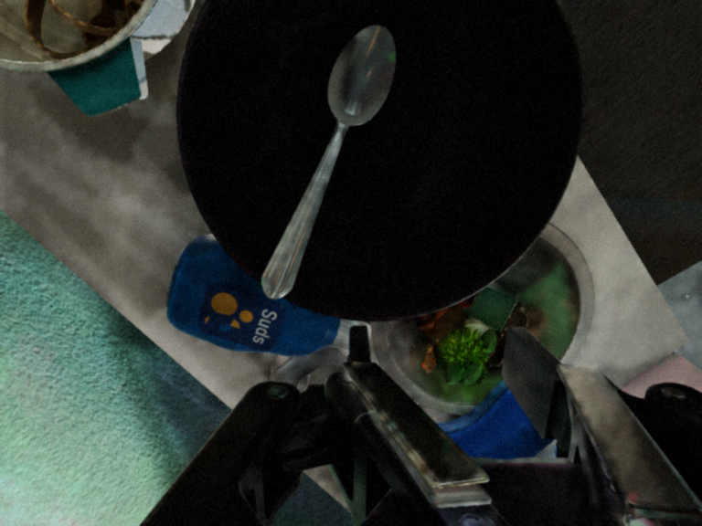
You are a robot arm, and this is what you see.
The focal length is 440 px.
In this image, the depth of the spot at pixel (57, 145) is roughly 26 cm.
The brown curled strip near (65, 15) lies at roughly 17 cm from the camera.
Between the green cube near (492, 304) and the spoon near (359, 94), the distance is 21 cm.
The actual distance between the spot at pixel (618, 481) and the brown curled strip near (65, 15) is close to 23 cm.
